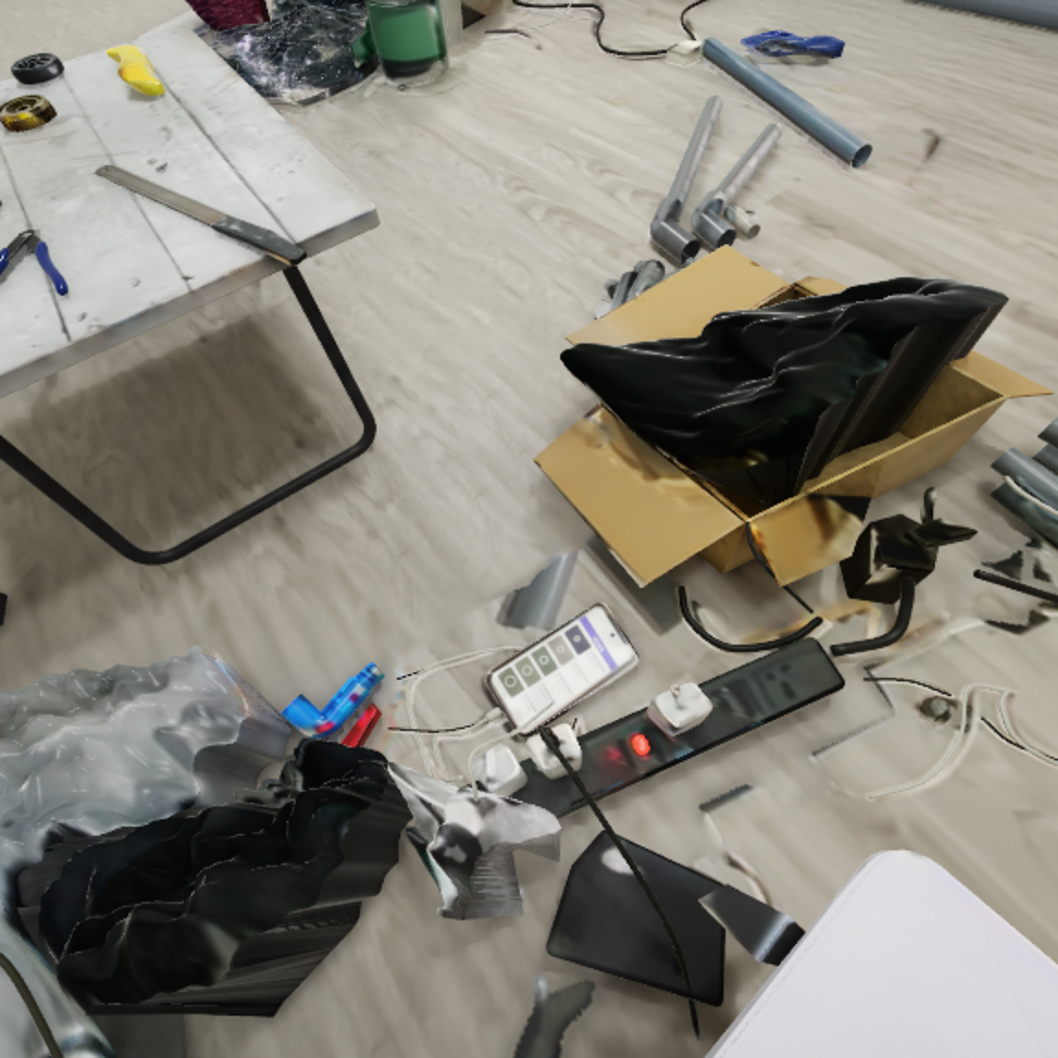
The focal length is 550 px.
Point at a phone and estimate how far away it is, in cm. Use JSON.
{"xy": [548, 669], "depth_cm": 57.7}
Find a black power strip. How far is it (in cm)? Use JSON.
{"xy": [592, 755], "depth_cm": 50.4}
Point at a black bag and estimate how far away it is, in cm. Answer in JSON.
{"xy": [197, 915], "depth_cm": 34.6}
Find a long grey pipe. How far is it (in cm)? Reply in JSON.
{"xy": [803, 116], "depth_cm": 108.2}
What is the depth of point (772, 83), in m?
1.14
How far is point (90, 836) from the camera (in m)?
0.39
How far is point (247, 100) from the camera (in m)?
0.63
